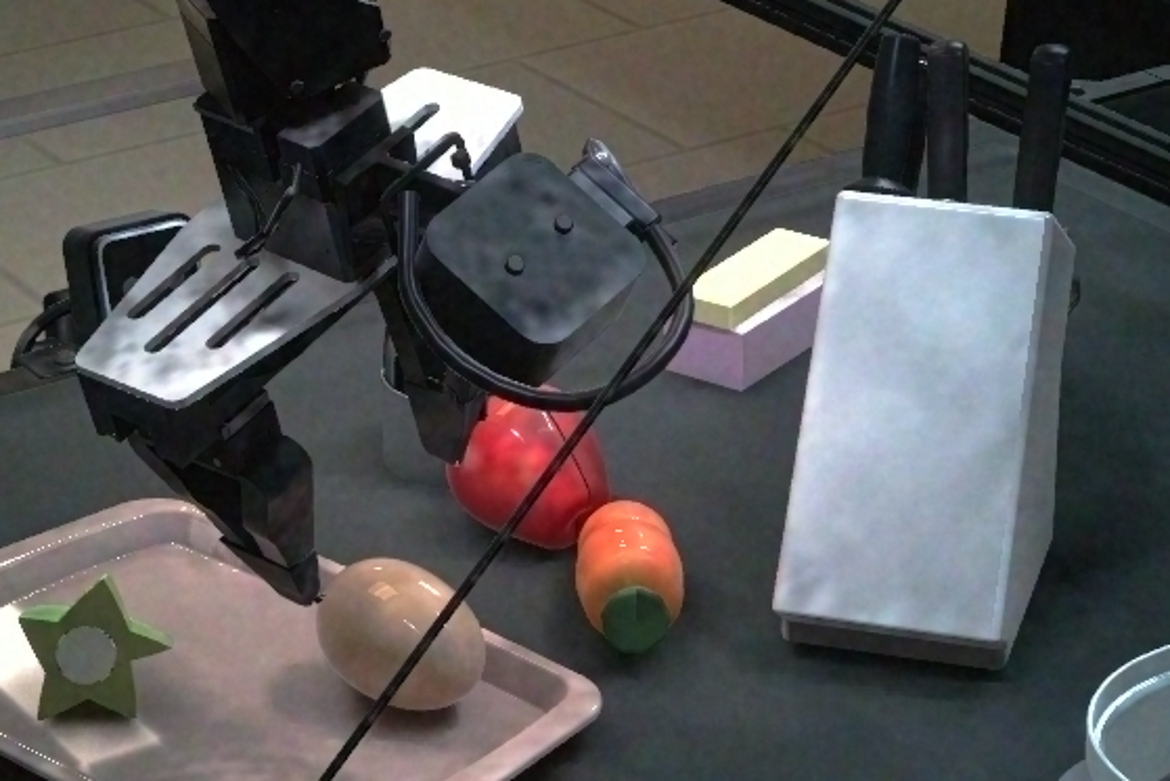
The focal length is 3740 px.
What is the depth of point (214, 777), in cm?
112.9
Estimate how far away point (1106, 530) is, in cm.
127.7
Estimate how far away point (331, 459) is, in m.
1.332
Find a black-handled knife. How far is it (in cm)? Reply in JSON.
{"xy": [1035, 176], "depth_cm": 118.9}
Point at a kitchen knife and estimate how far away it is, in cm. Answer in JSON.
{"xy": [949, 68], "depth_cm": 120.4}
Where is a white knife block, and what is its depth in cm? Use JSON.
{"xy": [951, 325], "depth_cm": 118.3}
